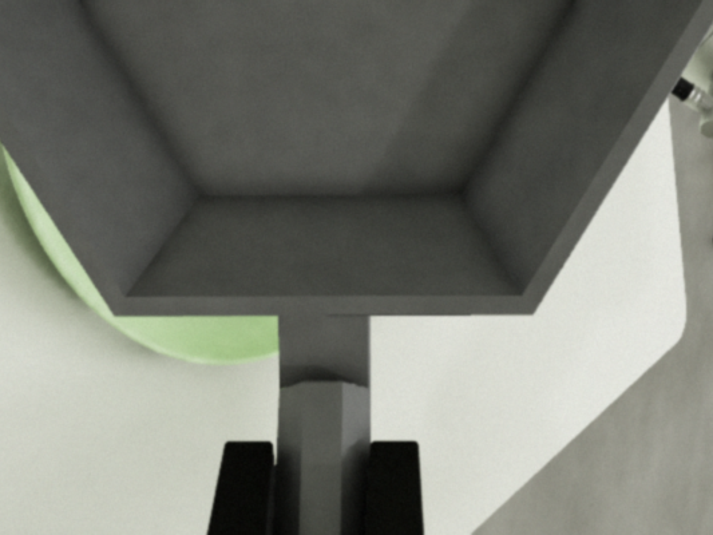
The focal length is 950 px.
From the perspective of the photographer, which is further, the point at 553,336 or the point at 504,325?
the point at 553,336

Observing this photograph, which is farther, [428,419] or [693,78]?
[428,419]

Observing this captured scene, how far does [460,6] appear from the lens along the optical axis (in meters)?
0.144

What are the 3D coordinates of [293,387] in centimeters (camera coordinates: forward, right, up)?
(13.3, -0.9, -1.7)

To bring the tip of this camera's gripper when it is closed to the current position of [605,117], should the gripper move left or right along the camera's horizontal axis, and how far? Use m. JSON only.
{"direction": "right", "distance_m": 0.039}

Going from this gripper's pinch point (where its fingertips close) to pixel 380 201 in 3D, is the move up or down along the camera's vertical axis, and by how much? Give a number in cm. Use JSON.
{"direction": "up", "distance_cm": 4.1}

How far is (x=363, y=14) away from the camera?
0.145 metres

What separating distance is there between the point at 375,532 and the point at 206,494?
273 millimetres

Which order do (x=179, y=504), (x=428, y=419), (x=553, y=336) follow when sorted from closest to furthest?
(x=179, y=504)
(x=428, y=419)
(x=553, y=336)

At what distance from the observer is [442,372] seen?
0.490 meters

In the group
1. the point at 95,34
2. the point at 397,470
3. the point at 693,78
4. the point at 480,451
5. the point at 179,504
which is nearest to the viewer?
the point at 397,470

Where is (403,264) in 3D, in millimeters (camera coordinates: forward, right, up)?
(137, 7, 0)

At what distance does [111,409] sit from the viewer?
1.121 ft

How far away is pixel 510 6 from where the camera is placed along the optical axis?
0.472 feet

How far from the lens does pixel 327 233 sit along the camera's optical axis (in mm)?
143

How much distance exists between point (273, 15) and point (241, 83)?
0.011 m

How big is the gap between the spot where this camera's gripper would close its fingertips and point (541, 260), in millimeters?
44

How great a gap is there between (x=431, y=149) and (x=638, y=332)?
0.551 meters

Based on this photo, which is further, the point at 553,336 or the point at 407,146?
the point at 553,336

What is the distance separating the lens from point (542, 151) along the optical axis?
138mm

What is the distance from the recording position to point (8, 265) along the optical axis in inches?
12.20

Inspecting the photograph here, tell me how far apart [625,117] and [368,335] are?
0.046 meters

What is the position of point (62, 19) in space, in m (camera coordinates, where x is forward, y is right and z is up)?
(0.142, -0.044, 0.037)

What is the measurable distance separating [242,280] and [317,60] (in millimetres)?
37

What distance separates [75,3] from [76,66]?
0.45 inches

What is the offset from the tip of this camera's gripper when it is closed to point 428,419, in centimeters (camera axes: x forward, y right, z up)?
(34.9, 4.2, -4.7)

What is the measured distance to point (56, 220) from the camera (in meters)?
0.131
